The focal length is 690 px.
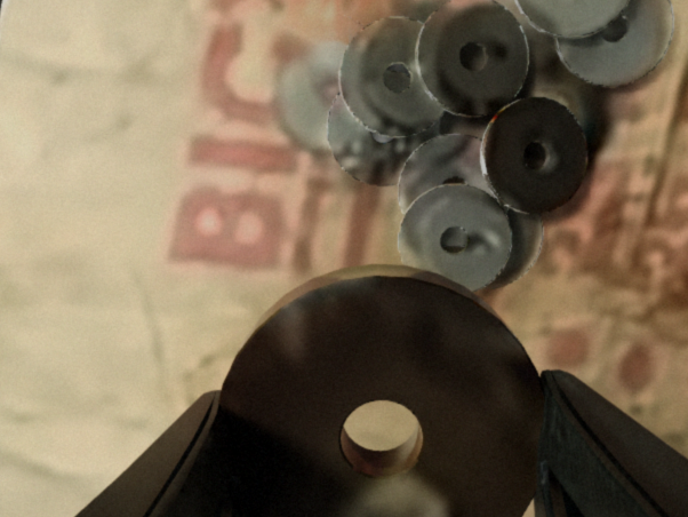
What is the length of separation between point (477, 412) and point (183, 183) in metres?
0.108

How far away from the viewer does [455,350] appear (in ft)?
0.296

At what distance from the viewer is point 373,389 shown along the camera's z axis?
0.300 feet

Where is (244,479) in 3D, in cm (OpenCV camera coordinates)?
(-1.4, 3.0, 9.4)

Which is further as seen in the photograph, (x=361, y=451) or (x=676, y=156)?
(x=676, y=156)

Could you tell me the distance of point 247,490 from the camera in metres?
0.095

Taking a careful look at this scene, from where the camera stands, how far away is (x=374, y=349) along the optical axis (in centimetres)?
9.0

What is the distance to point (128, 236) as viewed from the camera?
0.574ft

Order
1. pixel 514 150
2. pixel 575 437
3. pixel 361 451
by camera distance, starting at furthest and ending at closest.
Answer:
1. pixel 514 150
2. pixel 361 451
3. pixel 575 437

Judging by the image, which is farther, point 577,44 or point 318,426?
point 577,44

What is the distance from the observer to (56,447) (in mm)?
180

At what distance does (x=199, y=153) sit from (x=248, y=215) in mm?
20

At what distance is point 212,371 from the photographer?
181 mm

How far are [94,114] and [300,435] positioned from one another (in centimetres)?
11.2

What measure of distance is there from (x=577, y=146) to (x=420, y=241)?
46 mm

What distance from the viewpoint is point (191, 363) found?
0.180 meters

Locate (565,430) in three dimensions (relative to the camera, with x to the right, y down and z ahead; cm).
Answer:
(2.6, 2.0, 8.1)
